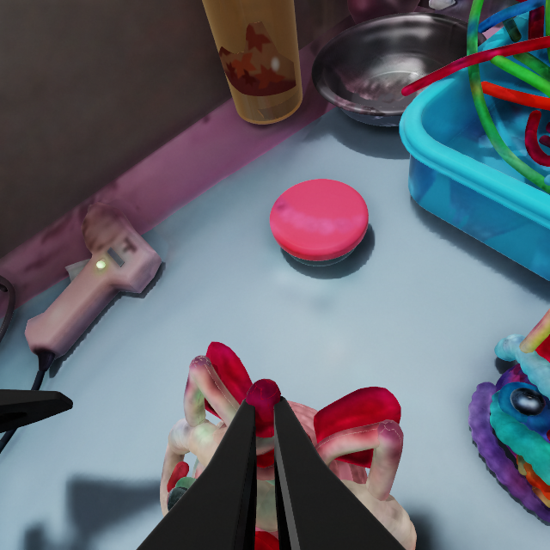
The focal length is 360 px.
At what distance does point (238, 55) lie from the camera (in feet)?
0.99

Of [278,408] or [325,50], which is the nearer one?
[278,408]

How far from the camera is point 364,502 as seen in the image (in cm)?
10.0

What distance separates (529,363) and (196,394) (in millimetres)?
156

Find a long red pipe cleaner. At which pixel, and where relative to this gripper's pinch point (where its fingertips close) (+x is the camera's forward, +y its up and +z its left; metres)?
(408, 88), offset (0.147, 0.169, -0.096)

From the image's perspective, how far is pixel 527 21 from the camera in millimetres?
264

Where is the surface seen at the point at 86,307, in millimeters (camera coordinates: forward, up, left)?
(274, -24, 143)

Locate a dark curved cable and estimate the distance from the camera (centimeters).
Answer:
(9,312), 29.7 centimeters

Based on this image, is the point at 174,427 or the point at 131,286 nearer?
the point at 174,427

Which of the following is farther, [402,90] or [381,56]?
[381,56]

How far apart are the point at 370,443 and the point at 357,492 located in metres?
0.02

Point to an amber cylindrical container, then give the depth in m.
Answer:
(270,42), 0.294 m

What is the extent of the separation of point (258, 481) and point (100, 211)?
281 mm

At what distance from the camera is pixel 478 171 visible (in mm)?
203

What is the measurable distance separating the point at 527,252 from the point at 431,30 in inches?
9.42

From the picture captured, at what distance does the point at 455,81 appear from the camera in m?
0.25

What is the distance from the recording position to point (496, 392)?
192mm

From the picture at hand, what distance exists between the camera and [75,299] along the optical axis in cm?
27.5

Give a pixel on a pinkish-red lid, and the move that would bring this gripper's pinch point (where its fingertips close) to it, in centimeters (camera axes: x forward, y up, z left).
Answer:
(316,223), offset (15.2, 7.6, -3.2)

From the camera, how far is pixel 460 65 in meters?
0.24

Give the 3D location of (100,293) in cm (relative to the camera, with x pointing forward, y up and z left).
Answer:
(27.9, -1.4, 13.5)

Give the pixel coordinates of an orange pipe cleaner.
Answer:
[542, 101]
